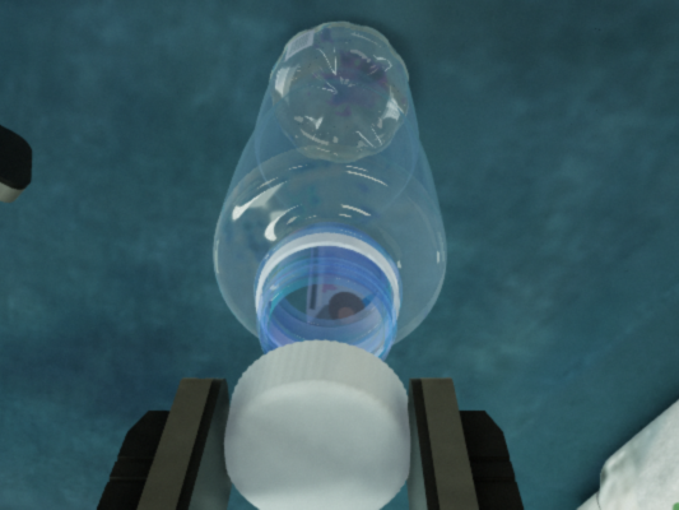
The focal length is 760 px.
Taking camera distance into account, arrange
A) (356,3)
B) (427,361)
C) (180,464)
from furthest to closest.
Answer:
(427,361) → (356,3) → (180,464)

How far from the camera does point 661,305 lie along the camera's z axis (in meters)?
0.358

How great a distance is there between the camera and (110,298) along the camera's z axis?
0.362 meters

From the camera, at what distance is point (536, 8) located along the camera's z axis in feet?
0.969

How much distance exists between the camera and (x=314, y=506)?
128 mm

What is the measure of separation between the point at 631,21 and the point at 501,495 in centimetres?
24.7

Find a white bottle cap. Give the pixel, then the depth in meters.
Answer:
(331, 407), 0.118 meters

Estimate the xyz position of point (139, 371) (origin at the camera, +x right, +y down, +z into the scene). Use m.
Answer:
(-0.100, 0.058, 0.382)

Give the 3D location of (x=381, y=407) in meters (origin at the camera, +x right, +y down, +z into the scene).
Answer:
(0.007, 0.024, 0.118)

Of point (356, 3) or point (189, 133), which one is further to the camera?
point (189, 133)

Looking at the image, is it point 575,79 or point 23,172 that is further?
point 575,79

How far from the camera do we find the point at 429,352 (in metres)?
0.374

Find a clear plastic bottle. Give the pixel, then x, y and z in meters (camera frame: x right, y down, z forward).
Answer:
(335, 256), at (-0.001, 0.000, 0.155)

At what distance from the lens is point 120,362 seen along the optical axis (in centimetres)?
37.9

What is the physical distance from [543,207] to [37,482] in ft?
1.002

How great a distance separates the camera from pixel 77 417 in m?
0.396

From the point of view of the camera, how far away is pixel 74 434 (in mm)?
402

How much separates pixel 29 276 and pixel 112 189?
0.063 metres

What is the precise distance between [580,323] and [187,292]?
18.8 cm
